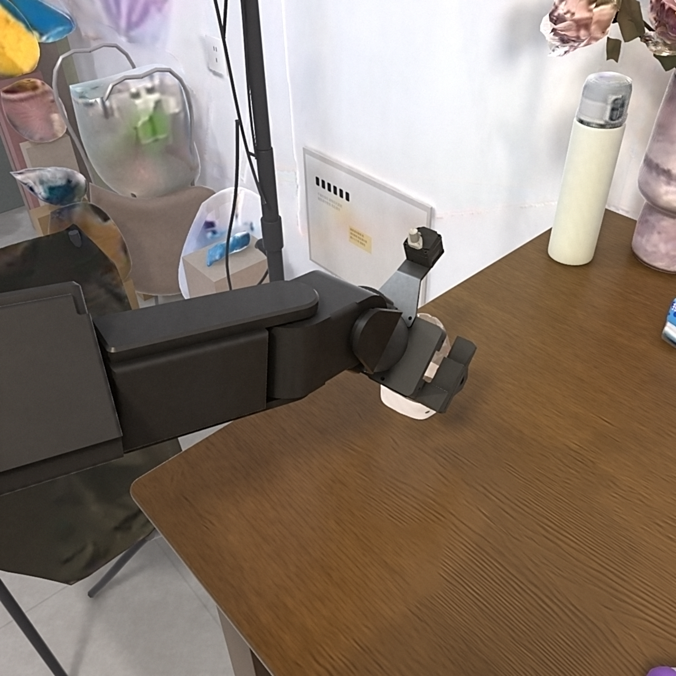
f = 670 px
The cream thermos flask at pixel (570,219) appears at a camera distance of 88 cm.
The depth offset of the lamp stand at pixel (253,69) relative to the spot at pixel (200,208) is -74 cm.
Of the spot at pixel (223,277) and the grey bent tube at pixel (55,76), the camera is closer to the spot at pixel (223,277).
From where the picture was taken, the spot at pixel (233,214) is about 119 cm away.
